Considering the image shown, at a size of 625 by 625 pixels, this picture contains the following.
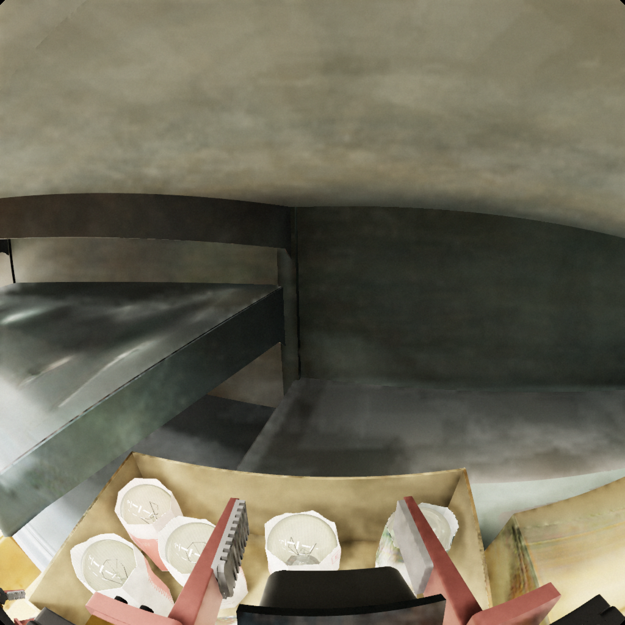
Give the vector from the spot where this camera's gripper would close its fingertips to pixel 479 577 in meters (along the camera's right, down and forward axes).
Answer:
(0.091, 0.062, -0.003)

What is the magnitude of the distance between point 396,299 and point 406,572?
37.5 centimetres

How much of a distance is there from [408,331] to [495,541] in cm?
34.4

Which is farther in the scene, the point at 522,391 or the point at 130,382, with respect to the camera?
the point at 522,391

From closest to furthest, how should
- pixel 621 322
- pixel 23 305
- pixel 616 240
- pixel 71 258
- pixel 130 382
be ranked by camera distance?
pixel 130 382 < pixel 616 240 < pixel 621 322 < pixel 23 305 < pixel 71 258

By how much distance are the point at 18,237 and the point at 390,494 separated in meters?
0.281

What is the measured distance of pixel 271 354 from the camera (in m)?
0.541

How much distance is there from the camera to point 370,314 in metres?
0.473

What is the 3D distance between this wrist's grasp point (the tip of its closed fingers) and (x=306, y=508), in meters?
0.121

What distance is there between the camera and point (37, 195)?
0.093 m

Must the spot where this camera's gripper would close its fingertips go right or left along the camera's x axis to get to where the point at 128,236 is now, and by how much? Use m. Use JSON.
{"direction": "left", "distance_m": 0.118}

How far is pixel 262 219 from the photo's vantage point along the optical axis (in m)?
0.353

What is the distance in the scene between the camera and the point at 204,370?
28.0cm

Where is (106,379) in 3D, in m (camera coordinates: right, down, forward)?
(-0.153, 0.050, 0.185)

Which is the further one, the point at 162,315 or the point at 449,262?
the point at 449,262

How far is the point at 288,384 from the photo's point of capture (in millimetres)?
536

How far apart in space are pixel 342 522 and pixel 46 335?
378mm

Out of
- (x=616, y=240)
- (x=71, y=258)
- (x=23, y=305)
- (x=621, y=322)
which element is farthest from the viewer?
(x=71, y=258)

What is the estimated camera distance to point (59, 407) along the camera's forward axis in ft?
0.469

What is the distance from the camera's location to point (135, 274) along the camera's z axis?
1.899ft

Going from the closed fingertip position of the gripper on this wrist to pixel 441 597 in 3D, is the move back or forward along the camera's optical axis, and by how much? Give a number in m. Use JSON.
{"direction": "back", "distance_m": 0.084}

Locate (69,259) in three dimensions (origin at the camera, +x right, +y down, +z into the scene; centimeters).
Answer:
(-67.2, -14.8, 63.7)

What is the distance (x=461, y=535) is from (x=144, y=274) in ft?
2.183

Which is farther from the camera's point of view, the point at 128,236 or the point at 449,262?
the point at 449,262

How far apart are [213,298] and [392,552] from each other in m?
0.377

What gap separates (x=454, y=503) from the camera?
0.188 meters

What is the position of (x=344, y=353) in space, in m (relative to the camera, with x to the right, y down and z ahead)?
(0.054, 0.069, 0.504)
